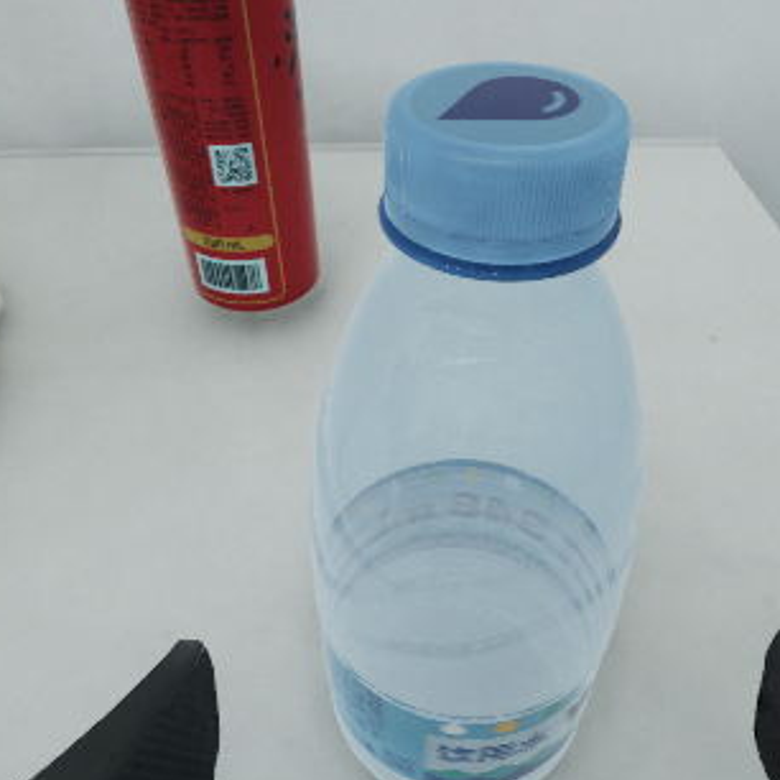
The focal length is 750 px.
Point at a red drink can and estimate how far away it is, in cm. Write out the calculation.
Position in the image: (233, 144)
Opposite edges: (150, 108), (302, 92)
Apparent span = √((302 - 150)² + (108 - 92)²) = 153 px
Real span ≈ 5.4 cm
Depth = focal length · real span / apparent span = 750 · 5.4 / 153 = 26.5 cm
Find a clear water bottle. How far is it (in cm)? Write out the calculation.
Position in the image: (467, 702)
Opposite edges: (311, 492), (636, 517)
Apparent span = √((636 - 311)² + (517 - 492)²) = 326 px
Real span ≈ 5.4 cm
Depth = focal length · real span / apparent span = 750 · 5.4 / 326 = 12.4 cm
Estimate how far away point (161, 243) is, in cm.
37.1
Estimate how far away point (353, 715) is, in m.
0.165
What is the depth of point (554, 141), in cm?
8.4
